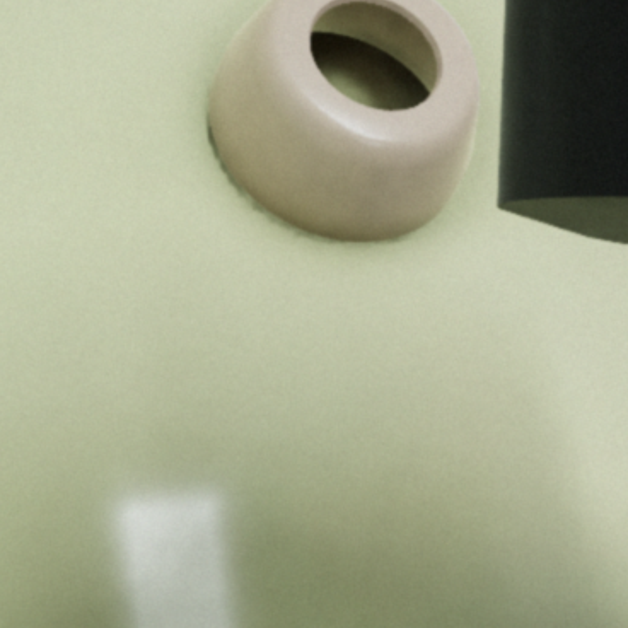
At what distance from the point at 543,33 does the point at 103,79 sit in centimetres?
13.5

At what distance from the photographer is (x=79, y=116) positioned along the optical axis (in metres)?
0.169

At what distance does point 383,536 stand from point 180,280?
42 mm

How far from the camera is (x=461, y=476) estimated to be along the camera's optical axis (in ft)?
0.521

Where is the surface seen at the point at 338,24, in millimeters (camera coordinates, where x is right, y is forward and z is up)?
(4, 181, 42)

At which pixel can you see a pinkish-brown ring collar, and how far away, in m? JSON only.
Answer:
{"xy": [352, 186], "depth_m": 0.161}

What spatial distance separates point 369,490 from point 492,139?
0.061 m

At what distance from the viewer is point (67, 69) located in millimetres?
171

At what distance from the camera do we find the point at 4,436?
0.147m

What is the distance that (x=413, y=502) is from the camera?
0.511 feet

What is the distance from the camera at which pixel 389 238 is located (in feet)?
0.562

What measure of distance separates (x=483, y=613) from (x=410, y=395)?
3.0 centimetres

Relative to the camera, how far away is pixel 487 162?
18.3cm

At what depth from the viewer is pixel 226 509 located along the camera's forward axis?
0.149 metres

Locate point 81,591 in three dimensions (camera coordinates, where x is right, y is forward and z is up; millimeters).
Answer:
(-26, 141, -31)
